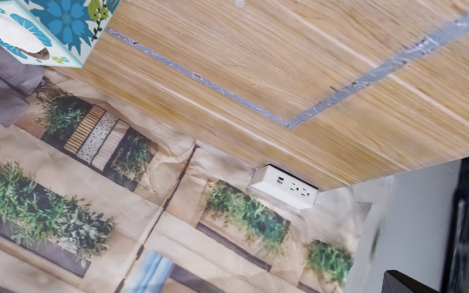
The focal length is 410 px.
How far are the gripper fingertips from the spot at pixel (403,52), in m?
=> 0.442
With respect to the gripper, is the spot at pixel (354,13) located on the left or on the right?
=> right
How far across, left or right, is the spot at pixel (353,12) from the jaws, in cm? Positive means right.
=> 15.8
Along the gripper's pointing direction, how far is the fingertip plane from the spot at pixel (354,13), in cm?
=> 37.4
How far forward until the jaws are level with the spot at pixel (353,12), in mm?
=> 374
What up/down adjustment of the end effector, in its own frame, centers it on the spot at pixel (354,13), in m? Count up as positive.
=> 0.044
